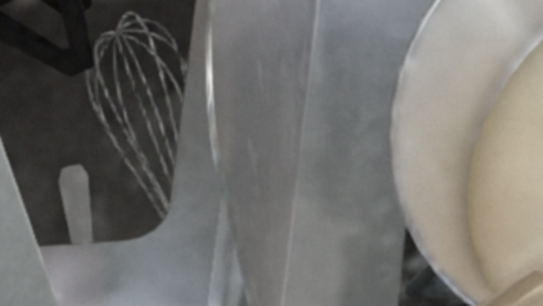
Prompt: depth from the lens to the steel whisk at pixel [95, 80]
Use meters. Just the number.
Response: 2.48

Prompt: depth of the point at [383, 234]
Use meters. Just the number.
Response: 1.97

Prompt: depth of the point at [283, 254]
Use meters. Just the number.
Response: 1.95

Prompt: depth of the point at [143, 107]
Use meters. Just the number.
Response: 2.42

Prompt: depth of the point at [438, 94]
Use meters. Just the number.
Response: 1.91

